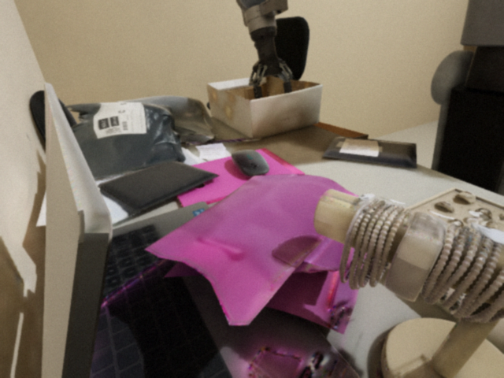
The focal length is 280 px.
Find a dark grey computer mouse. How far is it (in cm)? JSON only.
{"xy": [242, 160], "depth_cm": 54.1}
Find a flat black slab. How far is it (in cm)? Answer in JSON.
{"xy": [121, 198], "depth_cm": 47.1}
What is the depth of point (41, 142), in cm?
80.5
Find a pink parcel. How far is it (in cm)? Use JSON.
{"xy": [232, 246], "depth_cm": 24.7}
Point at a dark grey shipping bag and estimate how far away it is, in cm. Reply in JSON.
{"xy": [126, 127], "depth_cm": 60.1}
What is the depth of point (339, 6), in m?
1.99
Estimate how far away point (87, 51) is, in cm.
142.8
